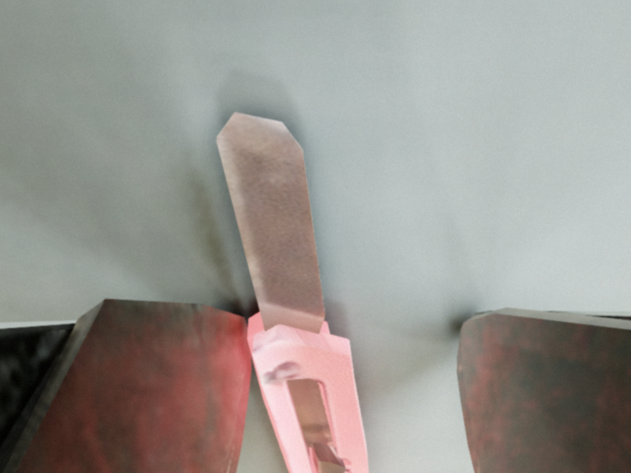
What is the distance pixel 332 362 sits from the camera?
0.089 meters

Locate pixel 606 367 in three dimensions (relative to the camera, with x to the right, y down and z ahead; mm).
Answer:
(20, 9, 40)

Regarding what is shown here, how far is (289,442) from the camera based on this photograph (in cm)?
10.8

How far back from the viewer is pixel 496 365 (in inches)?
2.69

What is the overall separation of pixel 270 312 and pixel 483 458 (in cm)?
3.4

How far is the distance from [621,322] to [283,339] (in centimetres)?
5.2

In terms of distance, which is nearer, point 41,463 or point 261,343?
point 41,463

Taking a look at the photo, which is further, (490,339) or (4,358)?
(490,339)

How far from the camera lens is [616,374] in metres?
0.038

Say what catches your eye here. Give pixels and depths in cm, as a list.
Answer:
- pink utility knife [287, 320]: 8.6 cm

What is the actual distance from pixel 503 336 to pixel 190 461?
0.036 meters

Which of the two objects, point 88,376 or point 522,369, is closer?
point 88,376

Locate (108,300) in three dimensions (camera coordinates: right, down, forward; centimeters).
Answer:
(-1.4, 0.4, 4.2)

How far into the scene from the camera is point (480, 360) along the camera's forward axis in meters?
0.077

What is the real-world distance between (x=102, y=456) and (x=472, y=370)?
5.6 centimetres

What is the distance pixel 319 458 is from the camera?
11.1 cm

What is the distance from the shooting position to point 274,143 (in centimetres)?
6.4

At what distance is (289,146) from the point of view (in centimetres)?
6.4
